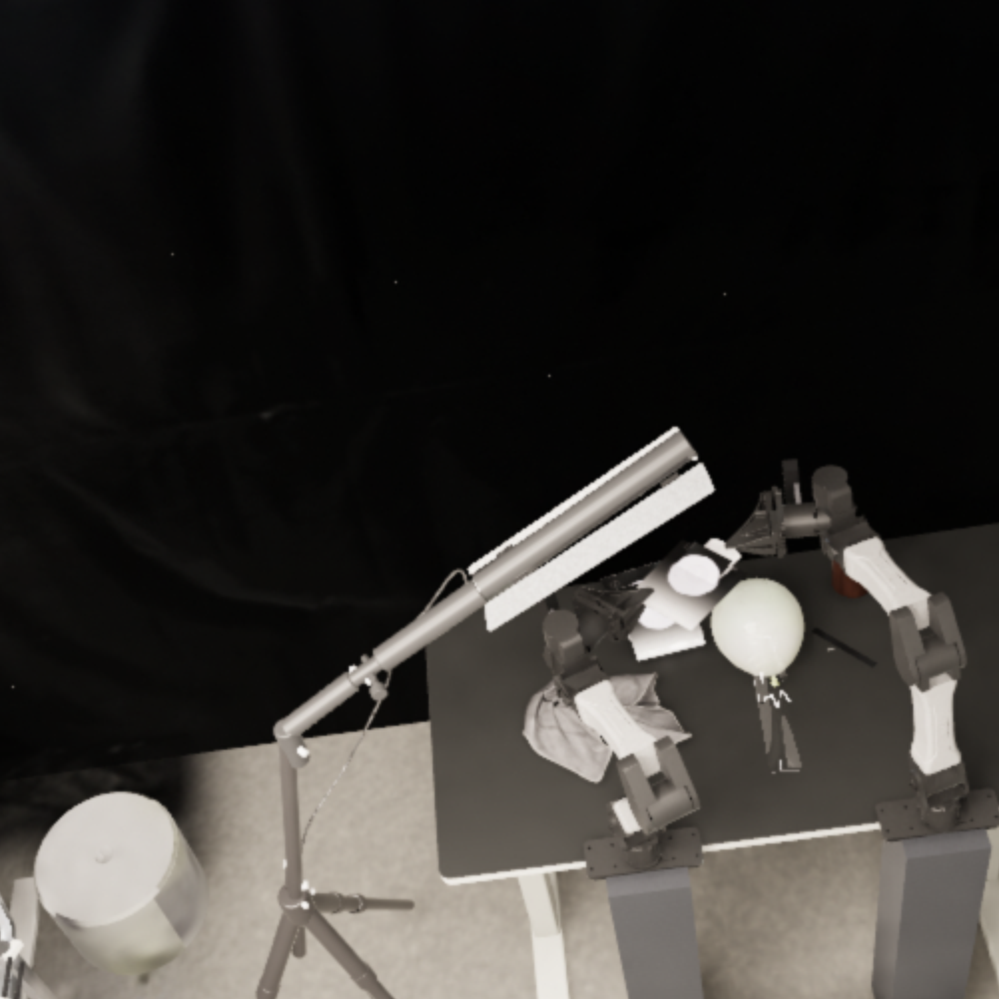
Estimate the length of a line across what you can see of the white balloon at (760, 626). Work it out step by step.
True size ≈ 16.6 cm
Edges: (728, 659), (793, 594)
Apparent size = √((793 − 728)² + (659 − 594)²) = 92 px
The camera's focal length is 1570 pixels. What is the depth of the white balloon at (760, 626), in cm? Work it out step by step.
Distance = focal length × true size ÷ apparent size = 1570 × 16.6 ÷ 92 = 283.3 cm
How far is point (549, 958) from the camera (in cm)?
343.6
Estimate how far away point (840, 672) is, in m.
2.861
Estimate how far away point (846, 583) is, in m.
2.934
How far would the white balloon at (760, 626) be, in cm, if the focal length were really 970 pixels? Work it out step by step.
Distance = focal length × true size ÷ apparent size = 970 × 16.6 ÷ 92 = 175.0 cm
